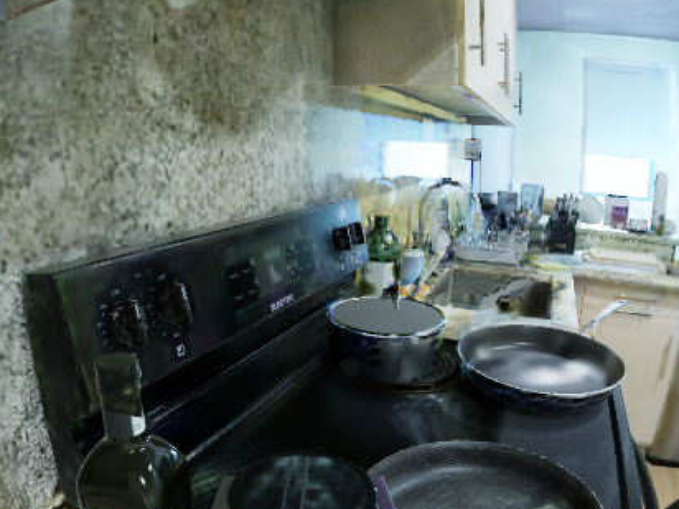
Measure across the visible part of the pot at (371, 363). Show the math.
True size: about 20.1 cm
Opposite edges: (328, 345), (441, 356)
Apparent size = sqrt((441 - 328)^2 + (356 - 345)^2) = 114 px
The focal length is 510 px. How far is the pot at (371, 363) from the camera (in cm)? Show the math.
Distance = focal length * true size / apparent size = 510 * 20.1 / 114 = 89.9 cm
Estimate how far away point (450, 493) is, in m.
0.544
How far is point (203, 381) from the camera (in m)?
0.661
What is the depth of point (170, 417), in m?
0.596
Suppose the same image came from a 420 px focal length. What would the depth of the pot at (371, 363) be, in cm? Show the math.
Distance = focal length * true size / apparent size = 420 * 20.1 / 114 = 74.1 cm
